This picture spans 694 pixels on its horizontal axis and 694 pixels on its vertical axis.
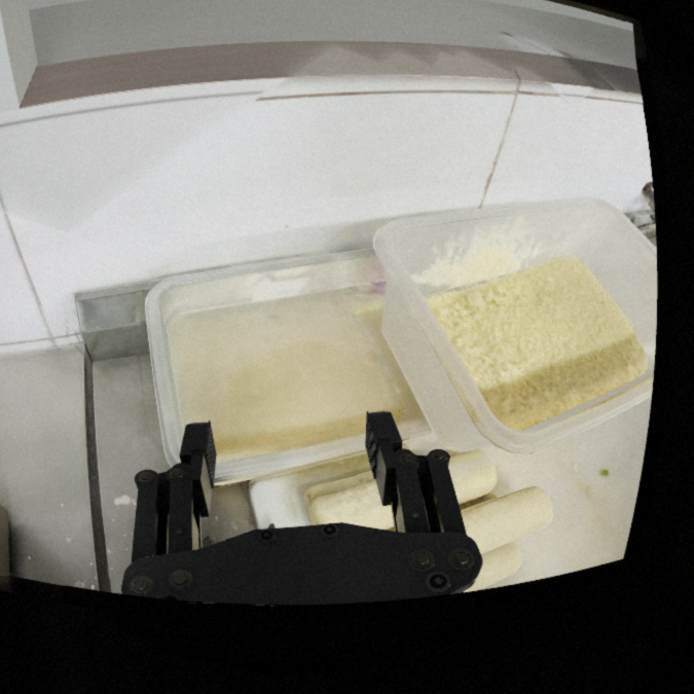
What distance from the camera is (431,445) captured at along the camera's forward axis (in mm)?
581

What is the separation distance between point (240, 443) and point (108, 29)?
67.0cm

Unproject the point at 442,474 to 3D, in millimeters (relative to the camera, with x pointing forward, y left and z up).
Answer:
(152, -30, -39)

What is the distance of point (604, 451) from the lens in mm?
606

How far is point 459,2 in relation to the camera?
0.978 meters

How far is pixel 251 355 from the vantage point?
1.801 feet

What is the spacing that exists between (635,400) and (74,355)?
2.079ft

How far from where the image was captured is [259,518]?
19.57 inches

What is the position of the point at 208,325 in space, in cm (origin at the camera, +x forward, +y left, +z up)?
(56.4, 15.8, 2.3)

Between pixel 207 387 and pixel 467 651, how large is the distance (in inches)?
20.58

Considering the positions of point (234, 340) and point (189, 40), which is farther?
point (189, 40)

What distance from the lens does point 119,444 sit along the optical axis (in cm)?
53.4

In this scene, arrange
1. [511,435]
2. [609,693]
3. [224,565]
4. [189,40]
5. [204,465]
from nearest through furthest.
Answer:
[609,693], [224,565], [204,465], [511,435], [189,40]

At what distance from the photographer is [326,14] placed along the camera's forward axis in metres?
0.753

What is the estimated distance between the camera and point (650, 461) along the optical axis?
0.022 m

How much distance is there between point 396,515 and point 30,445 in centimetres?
52.6

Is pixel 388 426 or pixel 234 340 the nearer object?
pixel 388 426
